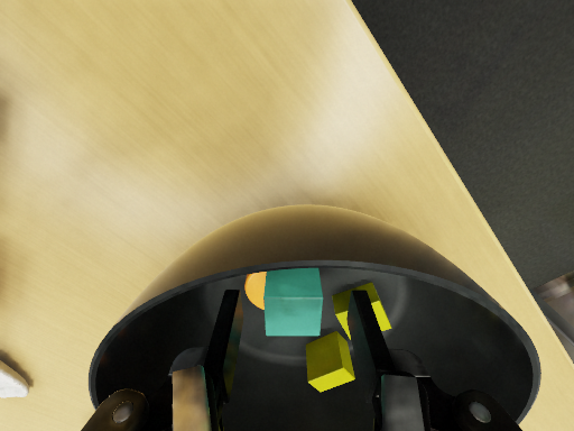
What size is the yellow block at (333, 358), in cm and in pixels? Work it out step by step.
Real size: about 3.0 cm
Endpoints: (307, 369), (349, 353)
Apparent size = sqrt((349 - 307)^2 + (369 - 353)^2) = 45 px
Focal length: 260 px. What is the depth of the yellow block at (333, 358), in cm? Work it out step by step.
Distance from the camera = focal length * real size / apparent size = 260 * 3.0 / 45 = 17.3 cm
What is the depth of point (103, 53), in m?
0.103
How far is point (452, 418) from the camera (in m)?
0.078
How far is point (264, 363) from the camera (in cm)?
18.9
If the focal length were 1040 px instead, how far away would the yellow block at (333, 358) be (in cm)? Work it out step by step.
Distance from the camera = focal length * real size / apparent size = 1040 * 3.0 / 45 = 69.3 cm
